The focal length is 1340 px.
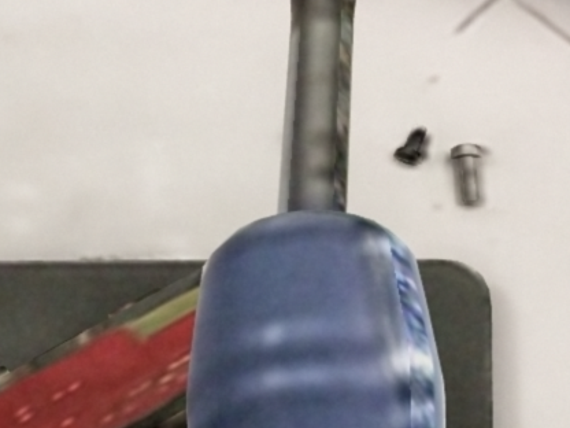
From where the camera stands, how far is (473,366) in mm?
214

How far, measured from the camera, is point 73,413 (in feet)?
0.56

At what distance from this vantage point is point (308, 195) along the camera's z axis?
126 millimetres

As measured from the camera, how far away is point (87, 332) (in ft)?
0.62

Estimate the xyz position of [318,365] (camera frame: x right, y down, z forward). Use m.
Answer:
(0.003, 0.012, 0.108)

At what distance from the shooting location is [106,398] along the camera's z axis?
0.17 metres

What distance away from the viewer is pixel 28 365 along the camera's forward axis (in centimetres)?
18.8

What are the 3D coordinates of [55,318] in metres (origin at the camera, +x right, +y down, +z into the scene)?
(-0.038, 0.017, 0.222)

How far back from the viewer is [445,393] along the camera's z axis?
0.695ft

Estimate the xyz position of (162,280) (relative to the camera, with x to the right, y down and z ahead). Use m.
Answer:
(-0.020, 0.011, 0.224)

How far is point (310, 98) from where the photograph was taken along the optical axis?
13.4 centimetres

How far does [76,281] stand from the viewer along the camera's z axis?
0.23 metres
